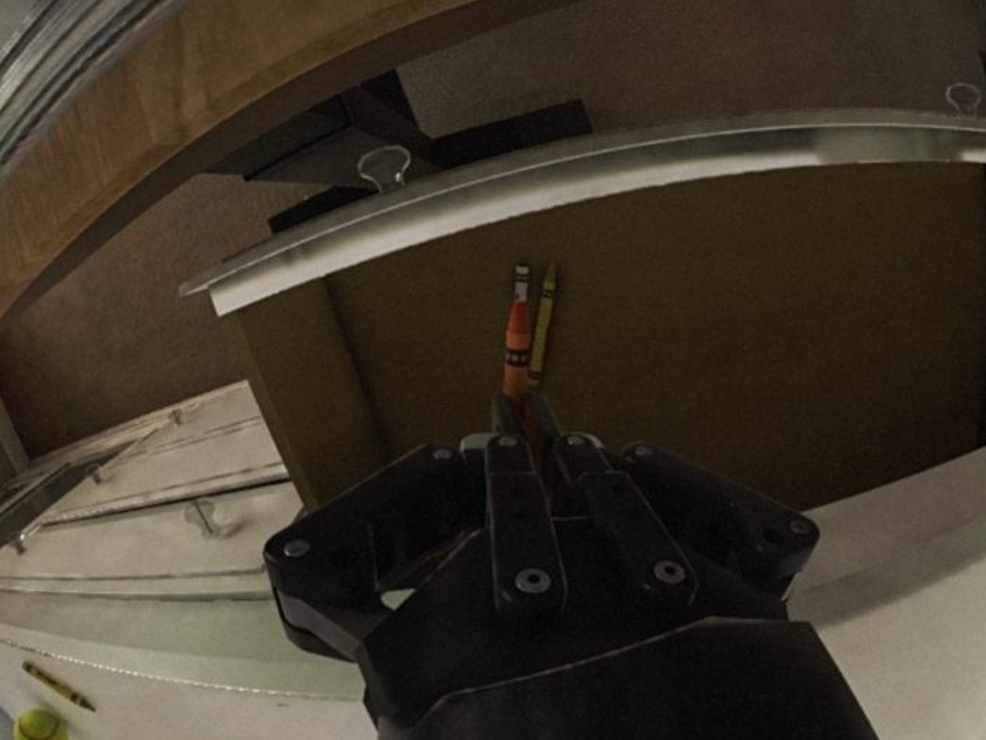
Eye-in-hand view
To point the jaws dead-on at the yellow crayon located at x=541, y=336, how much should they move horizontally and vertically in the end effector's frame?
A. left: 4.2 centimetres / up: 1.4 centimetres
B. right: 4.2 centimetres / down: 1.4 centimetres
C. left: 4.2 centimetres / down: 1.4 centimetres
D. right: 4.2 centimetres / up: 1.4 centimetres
B
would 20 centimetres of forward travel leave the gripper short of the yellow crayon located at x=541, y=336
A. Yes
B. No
B
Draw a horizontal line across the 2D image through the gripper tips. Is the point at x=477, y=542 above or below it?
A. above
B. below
B
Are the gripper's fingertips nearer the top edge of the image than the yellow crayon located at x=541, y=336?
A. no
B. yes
A
